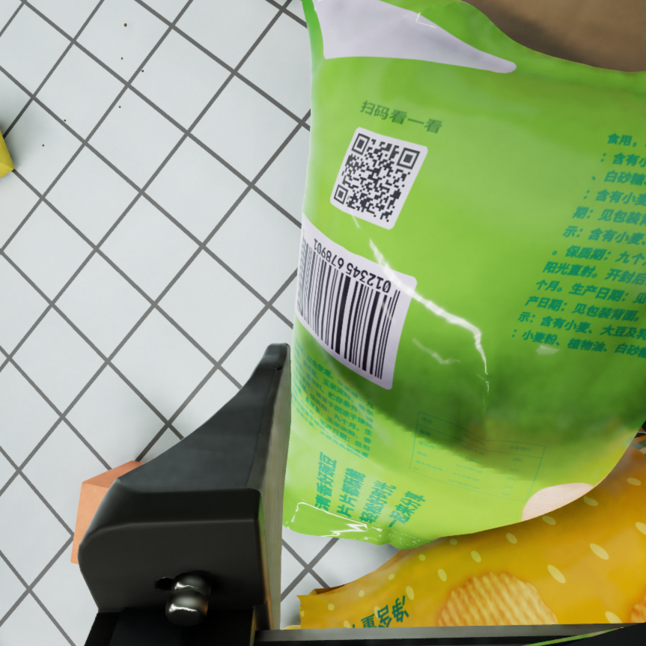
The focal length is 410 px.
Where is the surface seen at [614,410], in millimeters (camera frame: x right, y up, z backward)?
(66, -20, -96)

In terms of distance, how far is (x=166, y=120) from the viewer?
215 mm

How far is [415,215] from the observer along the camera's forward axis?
88 millimetres

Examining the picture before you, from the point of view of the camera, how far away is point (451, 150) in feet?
0.29

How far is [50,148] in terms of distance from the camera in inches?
8.88

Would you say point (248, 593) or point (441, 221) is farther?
point (441, 221)

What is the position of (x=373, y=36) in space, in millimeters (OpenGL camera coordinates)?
(12, 67, -96)

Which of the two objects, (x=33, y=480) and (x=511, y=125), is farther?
(x=33, y=480)

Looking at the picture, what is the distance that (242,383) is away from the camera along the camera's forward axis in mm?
198

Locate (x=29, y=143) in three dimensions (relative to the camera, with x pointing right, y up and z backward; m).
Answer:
(-0.170, 0.104, -0.228)

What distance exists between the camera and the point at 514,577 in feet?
0.43

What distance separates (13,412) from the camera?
0.22 m

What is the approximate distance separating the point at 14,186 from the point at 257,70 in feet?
0.51

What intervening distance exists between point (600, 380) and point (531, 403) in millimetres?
15

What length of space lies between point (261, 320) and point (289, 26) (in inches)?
5.92

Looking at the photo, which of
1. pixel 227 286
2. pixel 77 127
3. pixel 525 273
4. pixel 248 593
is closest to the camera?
pixel 248 593

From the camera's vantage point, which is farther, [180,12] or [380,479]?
[180,12]

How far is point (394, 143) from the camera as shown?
9.0 centimetres

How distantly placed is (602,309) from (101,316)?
21.7 centimetres

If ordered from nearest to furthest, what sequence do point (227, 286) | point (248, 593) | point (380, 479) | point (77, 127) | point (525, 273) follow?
point (248, 593)
point (525, 273)
point (380, 479)
point (227, 286)
point (77, 127)

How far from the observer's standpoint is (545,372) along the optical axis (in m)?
0.09

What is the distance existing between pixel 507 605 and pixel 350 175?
13.4 cm
